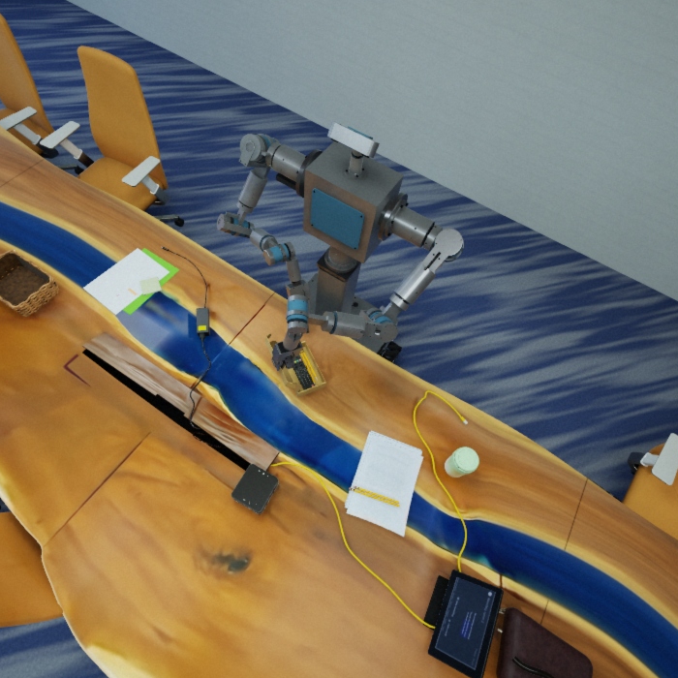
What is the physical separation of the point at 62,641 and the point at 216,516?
1.082 m

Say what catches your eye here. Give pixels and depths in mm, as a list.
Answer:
- black square box (251, 495): 1416 mm
- brown cardboard box (290, 381): 1628 mm
- brown wooden panel (122, 354): 1682 mm
- white paper sheet (109, 290): 1832 mm
- black tablet (473, 623): 1246 mm
- woven basket (23, 275): 1824 mm

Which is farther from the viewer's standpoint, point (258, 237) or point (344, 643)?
point (258, 237)

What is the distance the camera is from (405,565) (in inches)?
56.08

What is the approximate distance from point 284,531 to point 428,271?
0.993 m

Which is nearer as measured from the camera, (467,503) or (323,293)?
(467,503)

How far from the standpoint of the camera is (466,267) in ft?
9.915

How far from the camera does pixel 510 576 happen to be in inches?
56.69

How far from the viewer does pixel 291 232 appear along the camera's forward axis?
3021 millimetres

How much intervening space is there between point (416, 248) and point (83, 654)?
289.4 cm

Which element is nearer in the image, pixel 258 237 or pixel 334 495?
pixel 334 495

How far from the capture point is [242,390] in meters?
1.671

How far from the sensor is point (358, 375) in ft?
5.759

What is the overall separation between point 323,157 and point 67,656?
225.8 centimetres

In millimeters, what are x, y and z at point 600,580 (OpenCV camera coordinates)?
(904, 838, 1462)

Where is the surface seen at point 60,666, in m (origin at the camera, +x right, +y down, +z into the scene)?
(-1.170, 1.376, 1.731)

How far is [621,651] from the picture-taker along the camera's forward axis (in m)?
1.365

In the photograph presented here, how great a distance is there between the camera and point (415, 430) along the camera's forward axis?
65.44 inches
